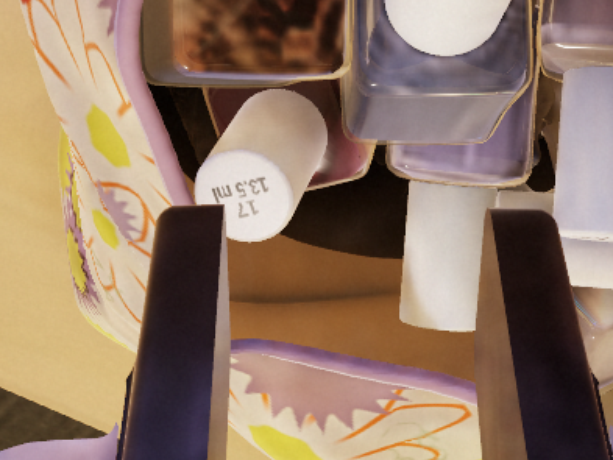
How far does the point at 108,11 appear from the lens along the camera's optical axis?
0.160 meters

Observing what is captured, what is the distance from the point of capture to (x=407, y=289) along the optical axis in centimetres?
22.0

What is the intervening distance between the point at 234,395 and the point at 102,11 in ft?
0.306

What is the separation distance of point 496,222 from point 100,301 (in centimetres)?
16.8

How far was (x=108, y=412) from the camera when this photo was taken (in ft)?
1.209

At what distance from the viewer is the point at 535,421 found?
85mm

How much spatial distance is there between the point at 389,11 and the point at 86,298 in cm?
13.4

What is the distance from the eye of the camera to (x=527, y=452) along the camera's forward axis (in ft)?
0.271

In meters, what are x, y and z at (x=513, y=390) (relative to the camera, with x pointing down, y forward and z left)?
(0.013, 0.089, -0.016)

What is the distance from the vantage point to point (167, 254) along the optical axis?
3.95 inches

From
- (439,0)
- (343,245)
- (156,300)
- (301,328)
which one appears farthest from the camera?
(301,328)

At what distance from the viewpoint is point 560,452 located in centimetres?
8.2

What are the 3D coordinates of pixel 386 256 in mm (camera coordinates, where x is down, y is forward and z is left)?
(6, 273, -19)

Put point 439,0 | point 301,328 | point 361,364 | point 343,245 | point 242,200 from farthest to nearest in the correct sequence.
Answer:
point 301,328 → point 343,245 → point 361,364 → point 242,200 → point 439,0

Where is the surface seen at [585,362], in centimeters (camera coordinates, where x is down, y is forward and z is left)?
(1.1, 9.1, -2.2)

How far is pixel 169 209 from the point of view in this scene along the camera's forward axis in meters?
0.106

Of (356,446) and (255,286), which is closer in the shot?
(356,446)

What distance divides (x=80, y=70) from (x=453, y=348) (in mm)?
156

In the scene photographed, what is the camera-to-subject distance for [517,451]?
8.7cm

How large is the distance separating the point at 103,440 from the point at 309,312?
0.765ft

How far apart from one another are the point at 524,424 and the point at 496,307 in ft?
0.055

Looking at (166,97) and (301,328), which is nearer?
(166,97)
